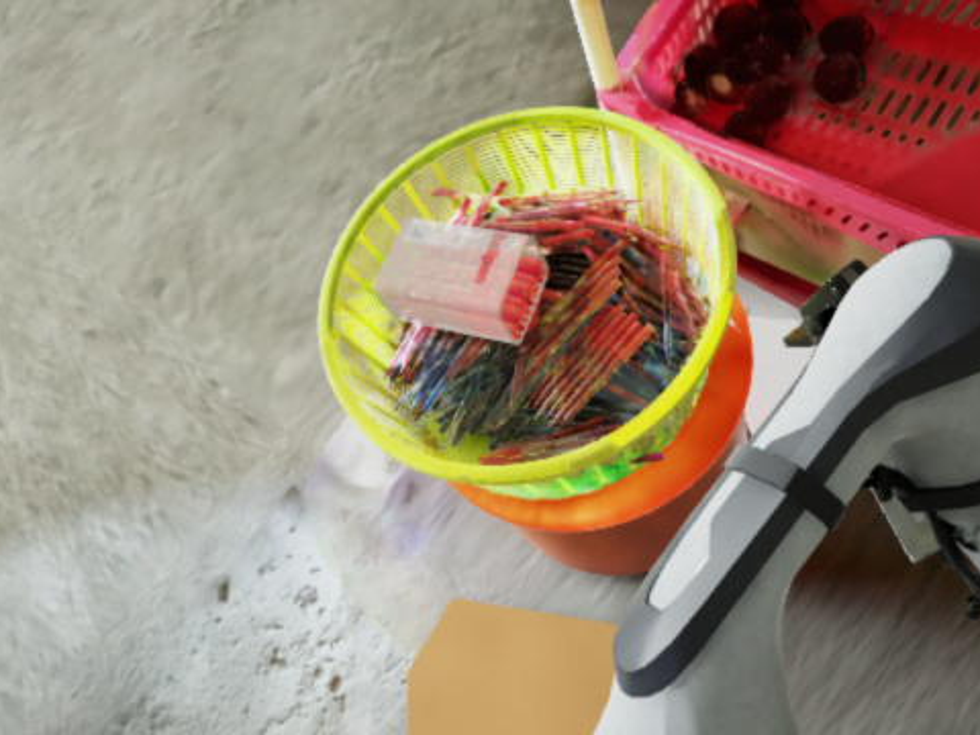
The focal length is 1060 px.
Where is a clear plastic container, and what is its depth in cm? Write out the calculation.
Position in the image: (470, 274)
Edges: (450, 330), (472, 227)
Size in pixels = sqrt((472 - 450)^2 + (330 - 227)^2) = 105 px
Physical size ≈ 10.8 cm
Depth = focal length * physical size / size in pixels = 1060 * 10.8 / 105 = 109.0 cm
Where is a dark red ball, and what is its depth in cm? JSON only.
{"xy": [772, 88], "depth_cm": 117.3}
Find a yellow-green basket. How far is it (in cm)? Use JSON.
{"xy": [464, 456], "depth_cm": 113.0}
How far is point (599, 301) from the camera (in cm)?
107.8
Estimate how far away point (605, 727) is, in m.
0.470
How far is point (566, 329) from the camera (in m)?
1.074
